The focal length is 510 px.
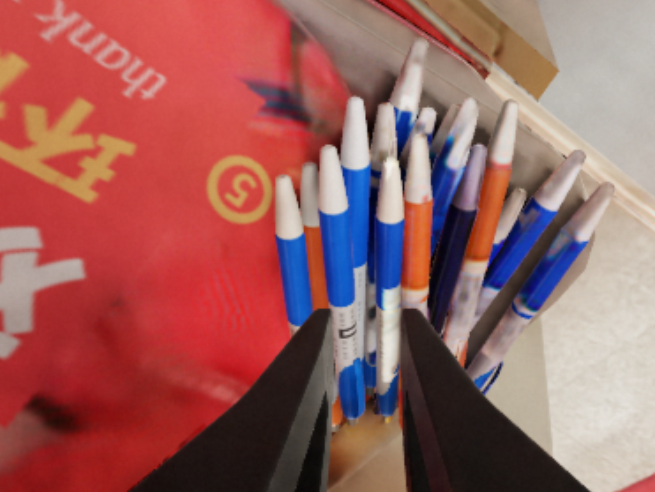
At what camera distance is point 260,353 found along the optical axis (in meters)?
0.200

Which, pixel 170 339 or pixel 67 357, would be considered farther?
pixel 170 339

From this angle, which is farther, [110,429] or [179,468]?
[110,429]

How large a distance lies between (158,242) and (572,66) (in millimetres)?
598

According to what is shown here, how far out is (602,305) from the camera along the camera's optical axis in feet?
2.503

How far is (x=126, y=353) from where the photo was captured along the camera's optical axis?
0.144 meters

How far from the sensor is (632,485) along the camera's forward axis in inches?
37.24

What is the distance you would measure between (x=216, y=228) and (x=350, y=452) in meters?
0.179

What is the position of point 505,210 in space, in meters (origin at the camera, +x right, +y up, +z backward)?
(0.063, 0.012, -0.171)

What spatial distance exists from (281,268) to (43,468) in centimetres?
8.6

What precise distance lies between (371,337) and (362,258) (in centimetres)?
4.4

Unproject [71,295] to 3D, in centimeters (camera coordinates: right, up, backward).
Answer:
(-6.4, -1.3, -13.7)

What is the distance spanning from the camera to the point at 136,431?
0.138m

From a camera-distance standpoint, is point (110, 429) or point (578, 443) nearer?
point (110, 429)

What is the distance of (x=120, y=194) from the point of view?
14.9 centimetres

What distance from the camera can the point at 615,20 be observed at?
0.553 metres

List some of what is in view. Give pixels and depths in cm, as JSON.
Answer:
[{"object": "blue pen", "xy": [336, 260], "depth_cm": 16.8}]

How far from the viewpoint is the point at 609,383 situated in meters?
0.839
